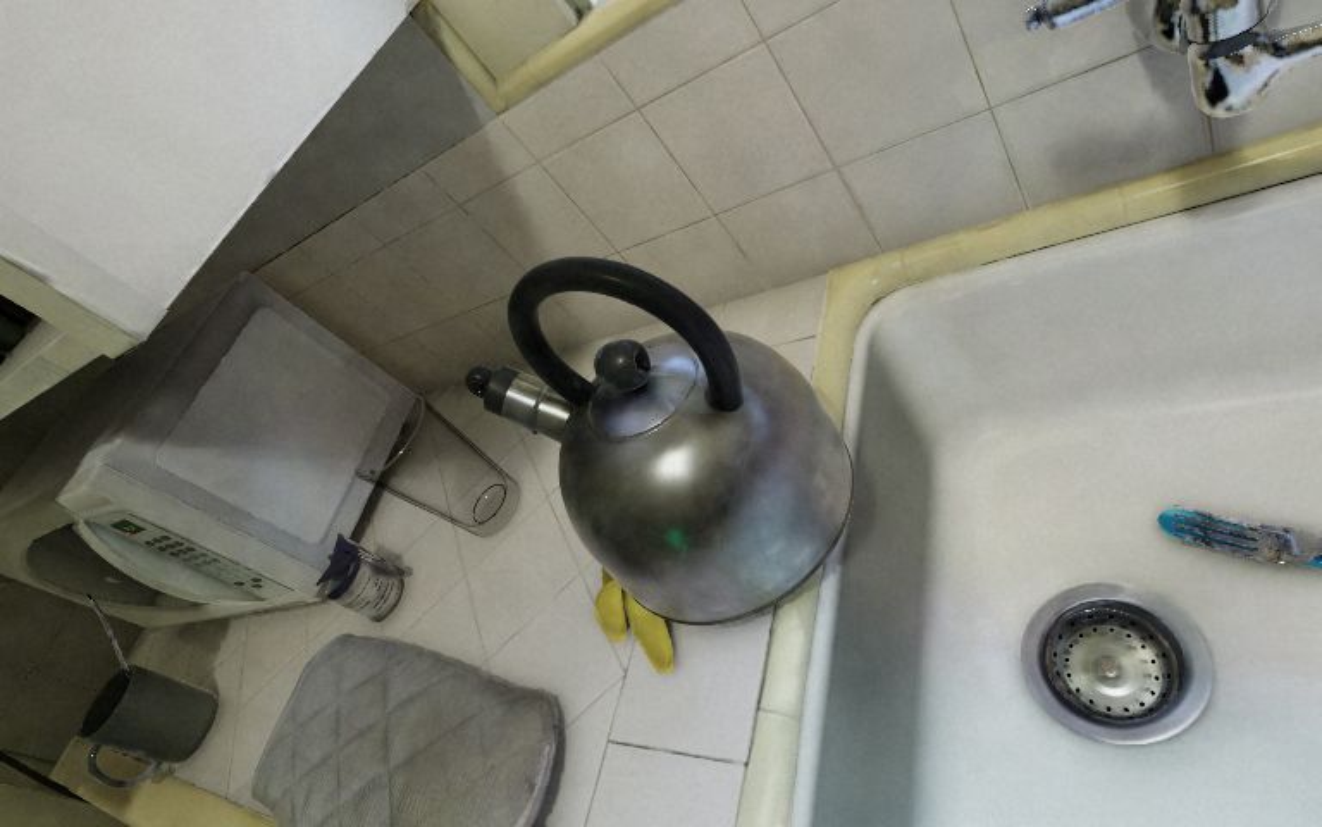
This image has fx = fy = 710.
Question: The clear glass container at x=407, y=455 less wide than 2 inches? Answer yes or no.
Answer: no

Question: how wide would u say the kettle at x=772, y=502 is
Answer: about 6.5 inches

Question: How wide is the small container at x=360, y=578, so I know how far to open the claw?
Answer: about 3.1 inches

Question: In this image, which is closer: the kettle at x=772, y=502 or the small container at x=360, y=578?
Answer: the kettle

